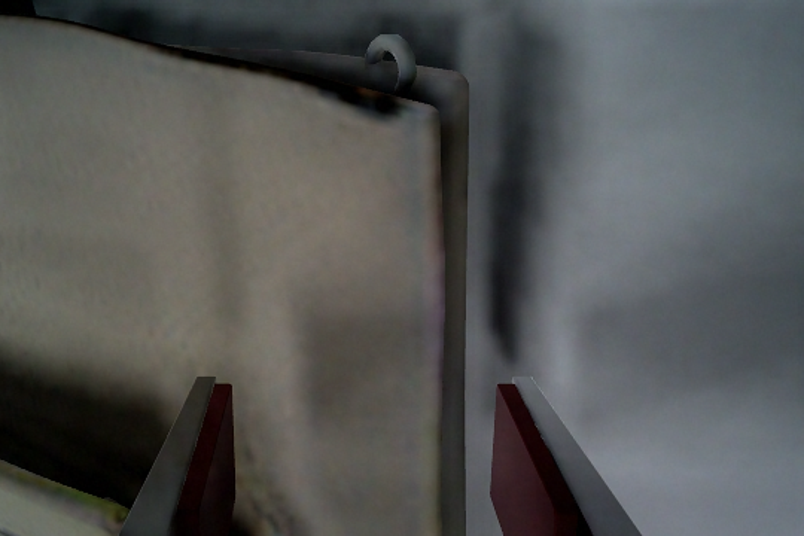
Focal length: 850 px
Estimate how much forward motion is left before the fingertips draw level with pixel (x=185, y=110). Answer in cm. 2.4 cm
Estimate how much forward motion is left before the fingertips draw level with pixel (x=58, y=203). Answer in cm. 4.8 cm
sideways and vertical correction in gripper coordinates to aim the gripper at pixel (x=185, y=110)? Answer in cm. Left by 3.4 cm and up by 5.7 cm
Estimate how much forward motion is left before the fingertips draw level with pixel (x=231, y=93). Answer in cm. 1.8 cm
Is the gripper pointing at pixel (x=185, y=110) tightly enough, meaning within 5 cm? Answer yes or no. No
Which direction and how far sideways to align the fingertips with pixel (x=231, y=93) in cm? Left by 2.4 cm
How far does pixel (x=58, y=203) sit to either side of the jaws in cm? Left by 6.7 cm
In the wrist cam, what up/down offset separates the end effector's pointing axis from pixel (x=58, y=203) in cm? Up by 3.4 cm
